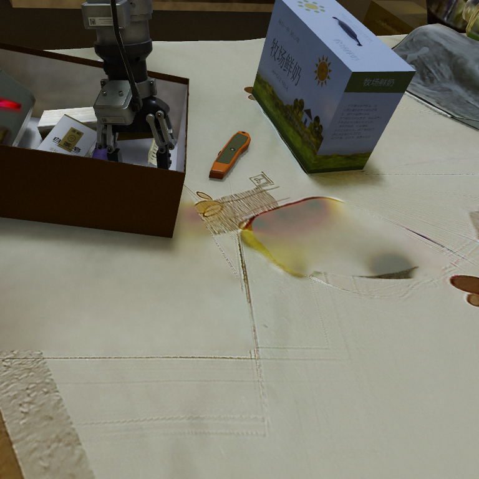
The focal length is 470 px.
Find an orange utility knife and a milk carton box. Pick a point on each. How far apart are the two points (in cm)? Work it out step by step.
Orange utility knife: at (222, 161), depth ≈ 77.6 cm
Milk carton box: at (339, 107), depth ≈ 73.7 cm
Offset in the image plane ≈ 20.1 cm
Depth offset = 77.6 − 73.7 = 3.9 cm
Straight-line distance = √(offset in the image plane² + depth offset²) = √(20.1² + 3.9²) = 20.5 cm
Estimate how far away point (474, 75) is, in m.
1.217
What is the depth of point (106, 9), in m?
0.472
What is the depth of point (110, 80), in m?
0.573
